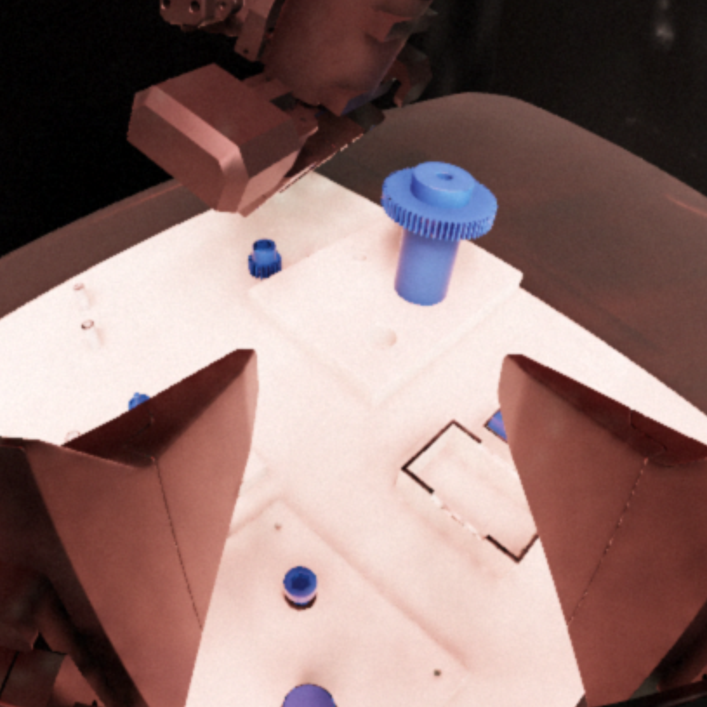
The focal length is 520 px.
[INFO] estimated depth of point <226, 589>: 0.189 m.
[INFO] point <436, 218> depth value: 0.249 m.
[INFO] Euclidean distance point <469, 195> to point <226, 589>: 0.219 m.
[INFO] depth of point <143, 256>: 0.344 m.
